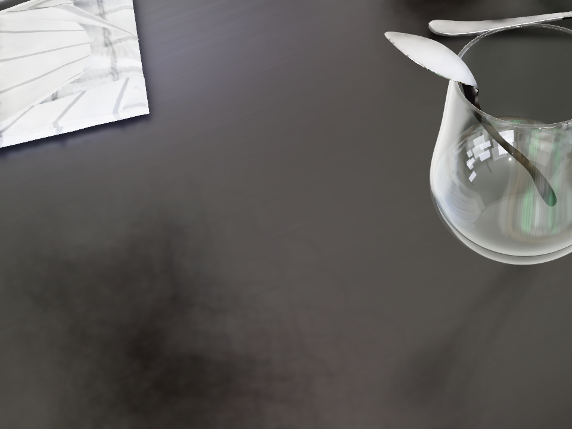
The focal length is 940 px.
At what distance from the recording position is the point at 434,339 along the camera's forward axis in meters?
0.465

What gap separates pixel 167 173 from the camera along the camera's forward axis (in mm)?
563

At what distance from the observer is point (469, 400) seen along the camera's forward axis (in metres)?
0.441

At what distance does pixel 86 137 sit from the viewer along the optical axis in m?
0.591

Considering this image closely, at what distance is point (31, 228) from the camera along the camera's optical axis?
546 millimetres

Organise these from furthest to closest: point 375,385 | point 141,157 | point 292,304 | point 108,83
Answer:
point 108,83
point 141,157
point 292,304
point 375,385

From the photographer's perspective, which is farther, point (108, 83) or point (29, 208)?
point (108, 83)

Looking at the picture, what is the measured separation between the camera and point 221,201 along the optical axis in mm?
543

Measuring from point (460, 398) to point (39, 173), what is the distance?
291mm

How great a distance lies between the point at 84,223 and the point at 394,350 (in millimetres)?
198

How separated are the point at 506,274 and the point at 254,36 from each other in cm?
25.4

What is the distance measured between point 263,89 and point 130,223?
12.9cm

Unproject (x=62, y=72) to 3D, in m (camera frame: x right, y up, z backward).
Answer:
(-0.147, 0.093, -0.619)

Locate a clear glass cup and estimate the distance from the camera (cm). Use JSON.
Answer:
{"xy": [543, 175], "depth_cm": 41.8}

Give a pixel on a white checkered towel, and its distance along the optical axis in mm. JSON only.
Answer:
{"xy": [84, 65], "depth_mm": 620}

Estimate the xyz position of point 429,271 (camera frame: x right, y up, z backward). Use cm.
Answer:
(7.5, -3.0, -49.3)

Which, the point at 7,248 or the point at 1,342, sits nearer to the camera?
the point at 1,342

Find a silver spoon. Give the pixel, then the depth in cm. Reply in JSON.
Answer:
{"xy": [427, 48], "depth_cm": 37.9}

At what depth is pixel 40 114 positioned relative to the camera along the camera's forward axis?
59.5 cm

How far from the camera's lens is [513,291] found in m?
0.478
